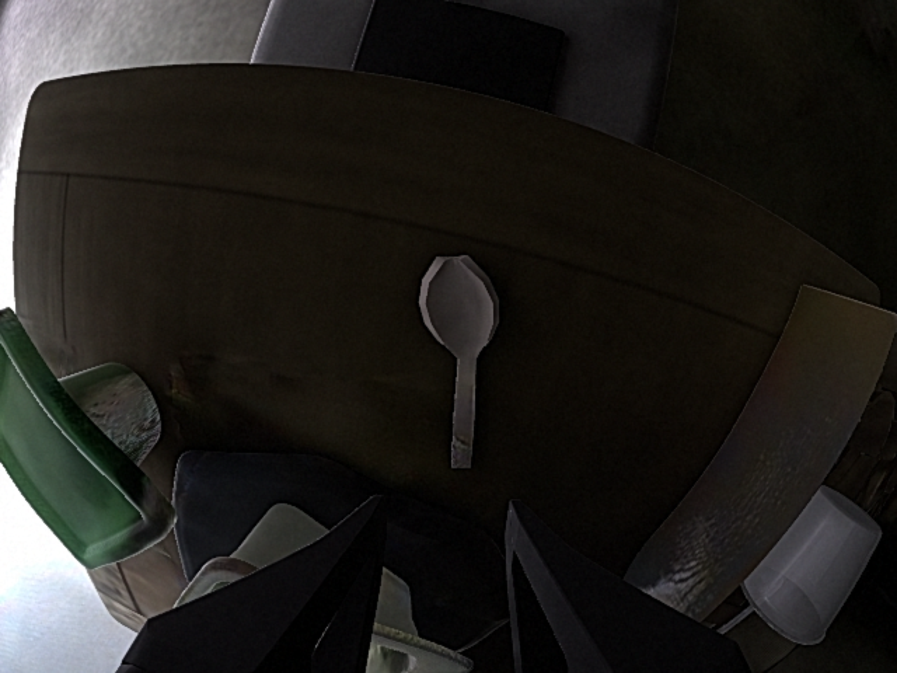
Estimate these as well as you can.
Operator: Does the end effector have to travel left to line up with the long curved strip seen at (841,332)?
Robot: No.
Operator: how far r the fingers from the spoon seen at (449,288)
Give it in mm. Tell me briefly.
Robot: Measured from the fingertips, the spoon is 99 mm away.
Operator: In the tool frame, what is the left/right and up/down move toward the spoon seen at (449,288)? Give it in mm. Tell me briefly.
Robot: Go 1 mm left and 47 mm up.
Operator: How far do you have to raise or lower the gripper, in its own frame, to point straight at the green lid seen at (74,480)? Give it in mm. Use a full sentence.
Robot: Looking through the wrist camera, the vertical separation between the gripper's forward line and the green lid seen at (74,480) is 31 mm down.
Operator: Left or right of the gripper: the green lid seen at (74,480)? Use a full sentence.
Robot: Measured against the claw, the green lid seen at (74,480) lies left.
